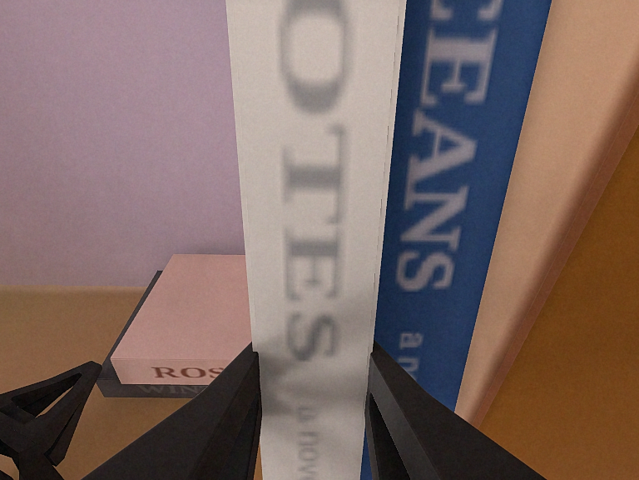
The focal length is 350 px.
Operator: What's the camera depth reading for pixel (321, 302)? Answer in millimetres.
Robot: 85 mm
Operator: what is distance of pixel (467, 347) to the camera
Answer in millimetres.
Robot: 124 mm
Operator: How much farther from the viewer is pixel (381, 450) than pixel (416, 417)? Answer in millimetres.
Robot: 24 mm
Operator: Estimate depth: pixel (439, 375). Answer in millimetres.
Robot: 130 mm
